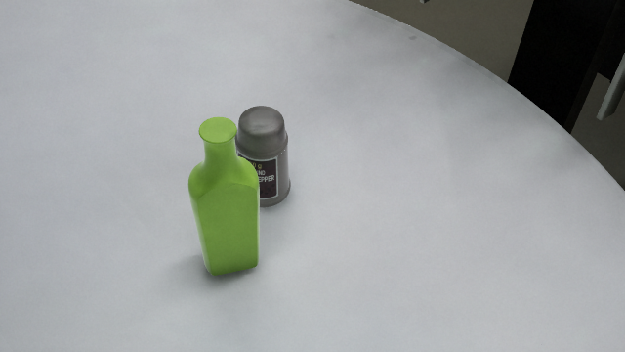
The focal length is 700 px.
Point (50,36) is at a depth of 25.1 inches.
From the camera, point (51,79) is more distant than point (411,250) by 4.1 inches.
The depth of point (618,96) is 22.0 inches.
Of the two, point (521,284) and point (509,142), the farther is point (509,142).
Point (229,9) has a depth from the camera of 26.8 inches.
